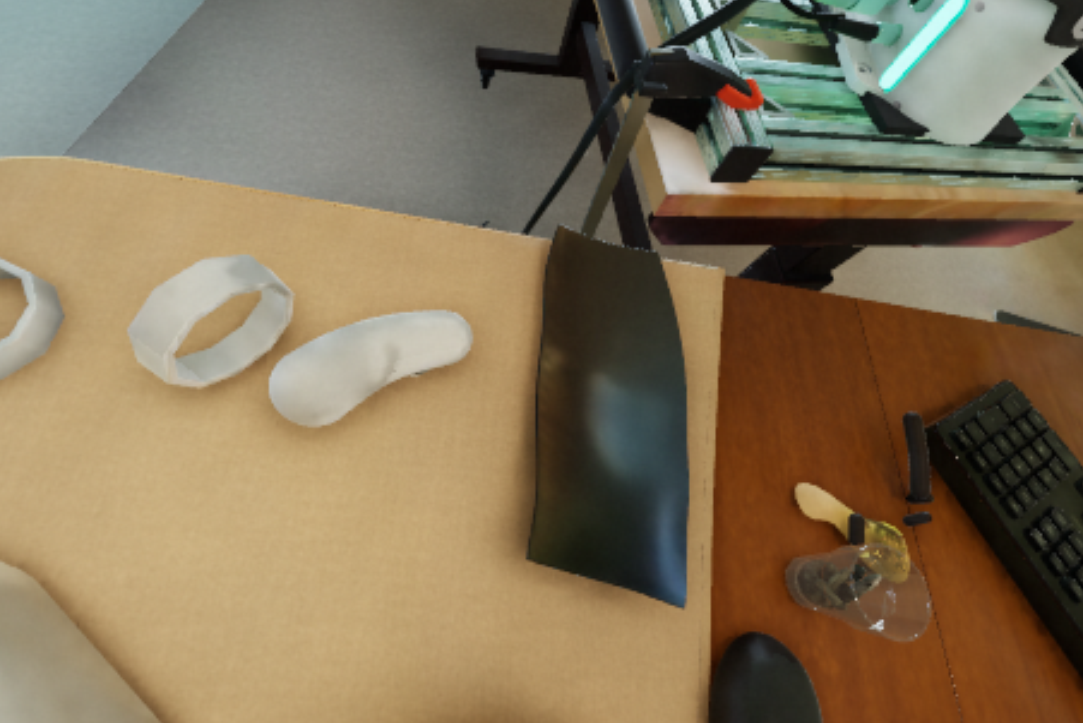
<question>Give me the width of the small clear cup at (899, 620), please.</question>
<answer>about 5.1 cm</answer>
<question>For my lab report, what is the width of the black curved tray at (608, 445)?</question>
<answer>about 11.2 cm</answer>
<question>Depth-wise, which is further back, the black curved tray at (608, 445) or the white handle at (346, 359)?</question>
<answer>the black curved tray</answer>
